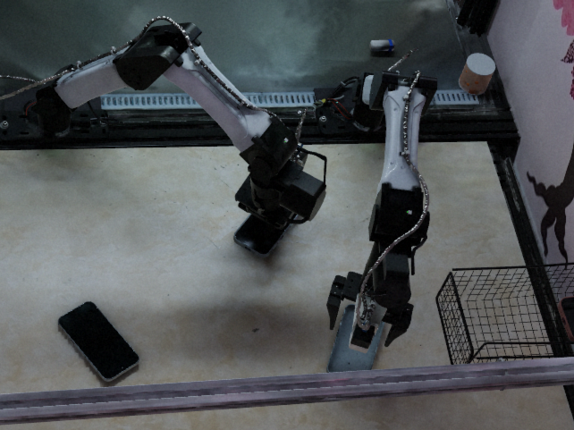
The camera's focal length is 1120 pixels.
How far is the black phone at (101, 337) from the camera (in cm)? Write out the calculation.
True span ≈ 7.3 cm
Edge pixels: (82, 354), (114, 327)
Apparent span = √((114 - 82)² + (354 - 327)²) = 42 px
Depth = focal length · true span / apparent span = 1120 · 7.3 / 42 = 194.7 cm
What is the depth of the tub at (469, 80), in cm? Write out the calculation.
True span ≈ 8.7 cm
Edge pixels: (468, 93), (485, 54)
Apparent span = √((485 - 468)² + (93 - 54)²) = 43 px
Depth = focal length · true span / apparent span = 1120 · 8.7 / 43 = 226.6 cm
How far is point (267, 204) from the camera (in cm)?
192.1
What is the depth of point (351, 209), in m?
2.115
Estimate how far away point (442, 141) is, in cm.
225.8
